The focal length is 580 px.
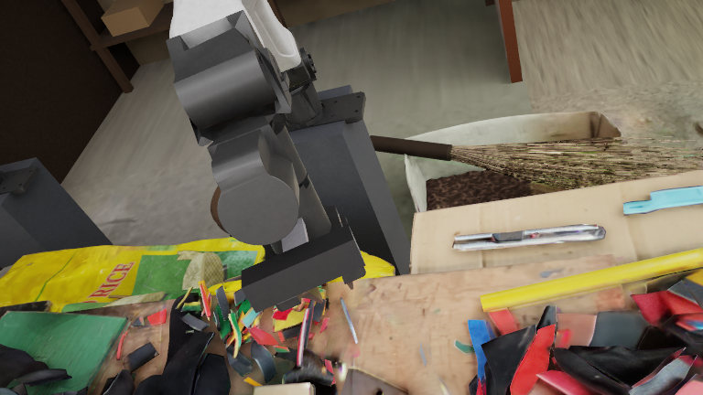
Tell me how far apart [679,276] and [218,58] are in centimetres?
46.1

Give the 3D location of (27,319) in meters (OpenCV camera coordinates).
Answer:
(-0.445, 0.168, 0.789)

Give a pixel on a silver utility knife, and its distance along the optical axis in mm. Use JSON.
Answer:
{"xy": [481, 242], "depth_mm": 642}

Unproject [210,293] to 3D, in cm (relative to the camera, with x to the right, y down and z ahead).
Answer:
(-18.0, 12.3, 73.5)

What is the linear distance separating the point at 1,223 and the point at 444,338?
0.94 metres

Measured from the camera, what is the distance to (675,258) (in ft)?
1.79

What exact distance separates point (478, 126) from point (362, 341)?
1231 mm

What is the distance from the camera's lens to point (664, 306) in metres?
0.52

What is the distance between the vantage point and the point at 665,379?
0.47m

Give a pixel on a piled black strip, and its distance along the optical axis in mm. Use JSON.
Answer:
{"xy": [185, 360], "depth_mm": 629}

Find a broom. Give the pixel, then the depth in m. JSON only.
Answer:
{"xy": [534, 159], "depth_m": 1.493}

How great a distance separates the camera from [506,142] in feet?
5.69

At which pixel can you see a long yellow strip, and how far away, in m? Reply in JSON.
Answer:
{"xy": [593, 278], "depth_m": 0.559}

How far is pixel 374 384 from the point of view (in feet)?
1.86

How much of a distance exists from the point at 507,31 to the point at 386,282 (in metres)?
1.57

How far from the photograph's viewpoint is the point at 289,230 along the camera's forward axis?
414 mm

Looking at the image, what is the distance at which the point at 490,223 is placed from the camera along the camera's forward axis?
0.67 metres

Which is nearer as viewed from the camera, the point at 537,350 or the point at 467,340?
the point at 537,350

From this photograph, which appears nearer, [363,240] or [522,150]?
[363,240]

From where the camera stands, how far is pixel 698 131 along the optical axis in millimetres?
1955

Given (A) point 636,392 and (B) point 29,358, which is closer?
(A) point 636,392
